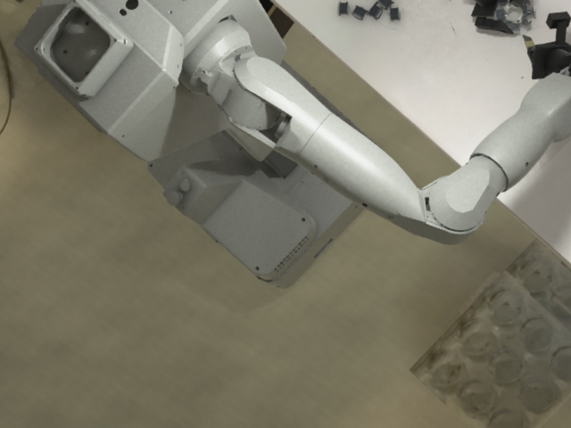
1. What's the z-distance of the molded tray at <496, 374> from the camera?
3.27 m from the camera.
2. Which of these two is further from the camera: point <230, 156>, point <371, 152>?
Point <230, 156>, by depth.
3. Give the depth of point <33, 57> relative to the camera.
It's 2.11 m away.
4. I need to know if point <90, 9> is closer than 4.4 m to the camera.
yes
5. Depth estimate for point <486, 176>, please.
Approximately 2.17 m.
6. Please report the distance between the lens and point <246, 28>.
Point <246, 28> sits about 2.28 m away.
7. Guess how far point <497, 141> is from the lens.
2.22 m, roughly.
